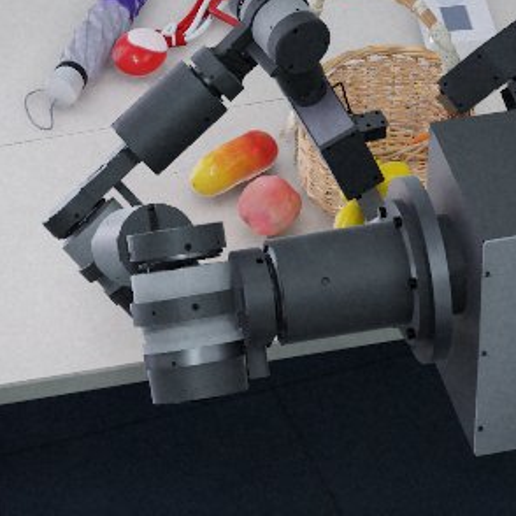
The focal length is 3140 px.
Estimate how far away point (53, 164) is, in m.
3.438
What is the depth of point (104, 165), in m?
2.983
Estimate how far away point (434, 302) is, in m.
2.682
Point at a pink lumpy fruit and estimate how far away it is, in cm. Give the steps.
Position in the image: (271, 206)
Edges: (247, 184), (289, 226)
Size in pixels = sqrt((289 - 247)**2 + (226 - 184)**2) = 59 px
True size ~ 6.2 cm
Depth = focal length * true size / size in pixels = 3140 * 6.2 / 59 = 330.0 cm
